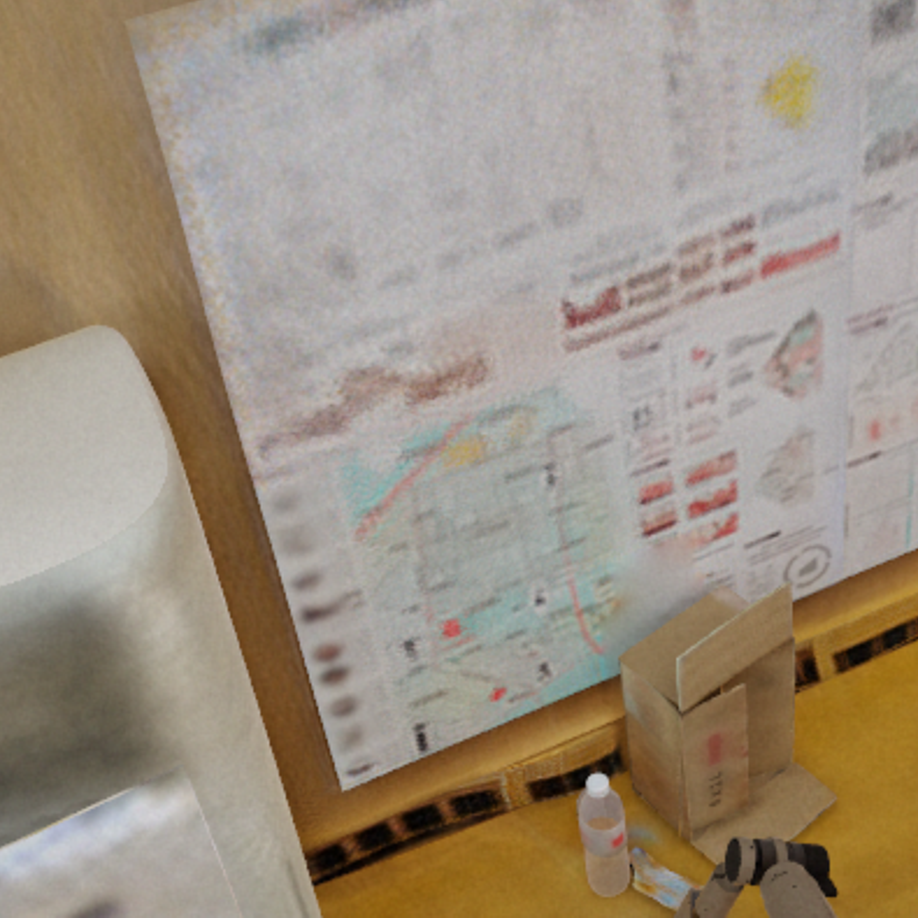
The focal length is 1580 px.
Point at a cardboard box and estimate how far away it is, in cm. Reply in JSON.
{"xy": [698, 709], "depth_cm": 218.7}
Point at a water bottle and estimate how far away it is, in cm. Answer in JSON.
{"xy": [596, 826], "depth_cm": 219.7}
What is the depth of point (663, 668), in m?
2.236
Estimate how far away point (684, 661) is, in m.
2.115
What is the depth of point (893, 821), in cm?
237.8
